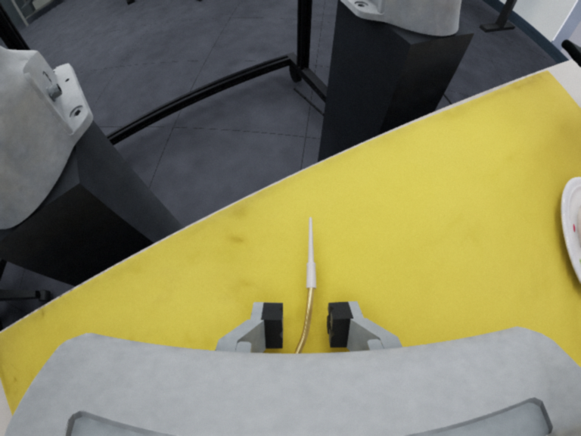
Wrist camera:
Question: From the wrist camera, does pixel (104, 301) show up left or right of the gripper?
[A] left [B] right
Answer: A

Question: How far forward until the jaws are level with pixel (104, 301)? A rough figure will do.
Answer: 1 centimetre

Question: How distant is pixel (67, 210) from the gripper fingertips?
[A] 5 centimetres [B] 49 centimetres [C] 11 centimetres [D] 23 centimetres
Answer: D

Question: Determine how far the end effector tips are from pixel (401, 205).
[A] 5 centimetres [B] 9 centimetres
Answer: B

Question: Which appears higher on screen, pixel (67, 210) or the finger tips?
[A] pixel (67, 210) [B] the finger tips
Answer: A

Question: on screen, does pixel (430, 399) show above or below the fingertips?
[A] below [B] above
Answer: A

